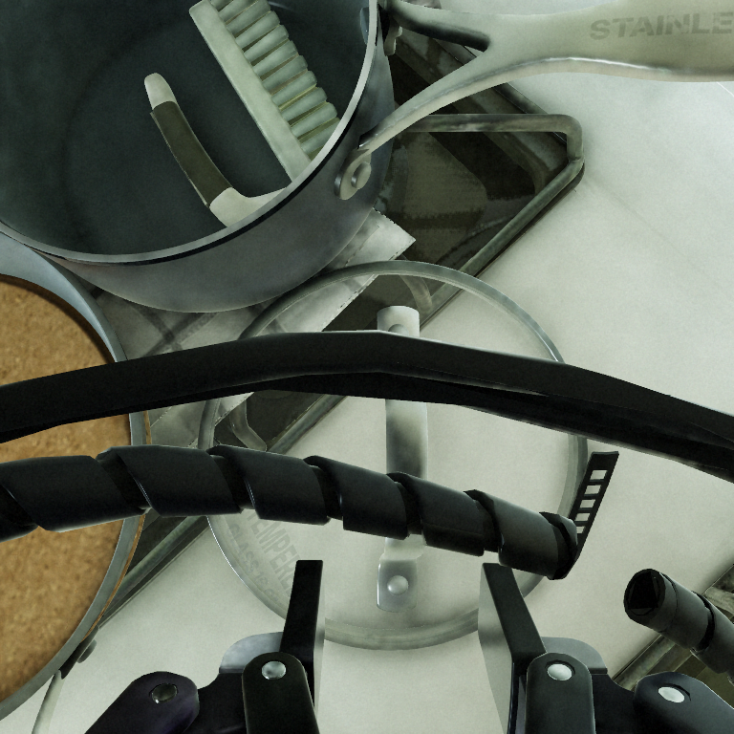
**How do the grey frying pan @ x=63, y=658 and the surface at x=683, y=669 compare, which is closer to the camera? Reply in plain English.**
I'd say the grey frying pan @ x=63, y=658.

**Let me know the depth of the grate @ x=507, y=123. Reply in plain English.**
It's roughly 31.6 cm from the lens.

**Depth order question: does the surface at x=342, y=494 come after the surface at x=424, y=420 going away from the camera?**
no

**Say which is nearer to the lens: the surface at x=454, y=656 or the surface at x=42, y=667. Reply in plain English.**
The surface at x=42, y=667 is the nearer one.

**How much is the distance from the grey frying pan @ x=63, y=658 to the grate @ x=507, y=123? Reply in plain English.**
Somewhere around 27.6 cm.

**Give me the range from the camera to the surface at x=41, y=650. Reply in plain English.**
About 25.7 cm.

